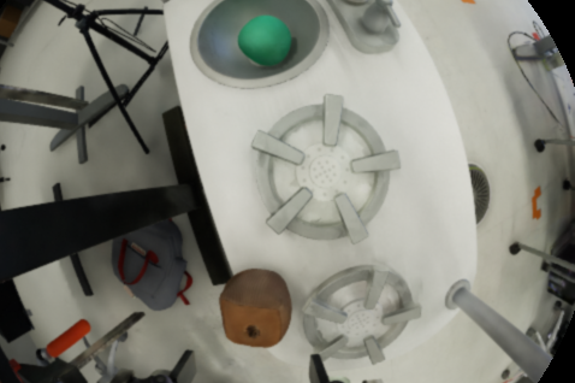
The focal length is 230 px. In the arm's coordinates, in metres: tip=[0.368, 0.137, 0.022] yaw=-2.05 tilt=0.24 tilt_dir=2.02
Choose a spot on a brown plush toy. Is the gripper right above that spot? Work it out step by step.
Brown plush toy: pixel (261, 314)
Where the gripper would land: (261, 331)
Offset right in the image ≈ 0.001 m
Offset up in the image ≈ 0.018 m
Image right, in the arm's axes = (cos(yaw), sin(yaw)) = (cos(-2.05), sin(-2.05)) = (-0.461, -0.887)
Image up, in the arm's axes = (-sin(yaw), cos(yaw)) = (0.887, -0.461)
Move = offset right * image right + offset up * image up = 0.001 * (-0.461, -0.887) + 0.018 * (0.887, -0.461) = (0.016, -0.009) m
Goal = tip + move = (0.368, 0.137) + (0.016, -0.009) = (0.384, 0.128) m
Length of the move = sqrt(0.016^2 + (-0.009)^2) = 0.018 m
Lined up (within 0.02 m)? 0.018 < 0.02, so yes
